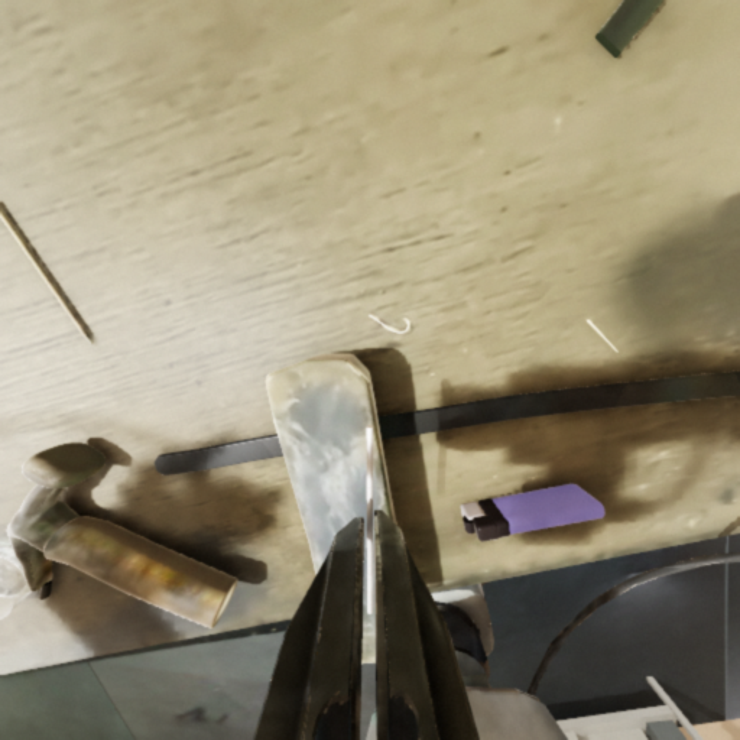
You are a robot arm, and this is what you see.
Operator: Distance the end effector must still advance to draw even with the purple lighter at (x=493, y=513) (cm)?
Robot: Roughly 5.2 cm.
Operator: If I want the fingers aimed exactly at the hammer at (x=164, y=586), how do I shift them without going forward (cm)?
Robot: Jog 13.6 cm left and 8.7 cm down.
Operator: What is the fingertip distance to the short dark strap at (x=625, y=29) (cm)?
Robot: I estimate 26.2 cm.
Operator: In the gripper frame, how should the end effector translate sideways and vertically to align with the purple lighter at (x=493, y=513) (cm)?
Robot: The sideways and vertical offset from the gripper's axis to the purple lighter at (x=493, y=513) is 8.0 cm right and 3.8 cm down.
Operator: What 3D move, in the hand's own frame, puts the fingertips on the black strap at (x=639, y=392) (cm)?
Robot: To get to the black strap at (x=639, y=392): 17.0 cm right, 4.2 cm up and 5.3 cm forward.
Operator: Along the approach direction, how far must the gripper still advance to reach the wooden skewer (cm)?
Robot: Approximately 5.5 cm.
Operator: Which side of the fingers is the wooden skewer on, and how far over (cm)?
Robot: 19.2 cm left to line up with the wooden skewer.
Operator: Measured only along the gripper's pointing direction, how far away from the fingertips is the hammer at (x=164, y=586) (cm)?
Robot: 5.1 cm forward.
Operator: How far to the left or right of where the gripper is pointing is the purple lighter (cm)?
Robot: Looks like 8.0 cm right.
